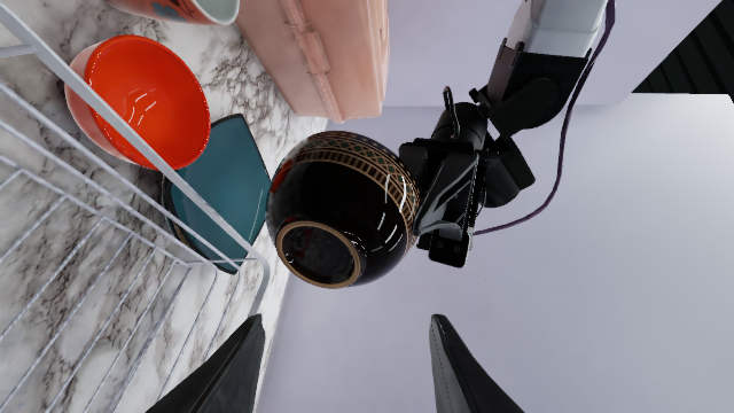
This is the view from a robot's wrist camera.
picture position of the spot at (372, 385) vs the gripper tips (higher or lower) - lower
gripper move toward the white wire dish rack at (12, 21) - left 5.6 inches, up 5.2 inches, forward 1.2 inches
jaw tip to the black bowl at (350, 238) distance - 1.9 inches
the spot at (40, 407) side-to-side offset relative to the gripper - left 10.3 inches
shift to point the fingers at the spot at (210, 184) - left 7.9 inches, up 1.2 inches
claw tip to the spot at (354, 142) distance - 4.1 inches
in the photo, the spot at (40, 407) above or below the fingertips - below
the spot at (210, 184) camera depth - 13.2 inches
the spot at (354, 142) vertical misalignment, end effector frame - up 3.3 inches
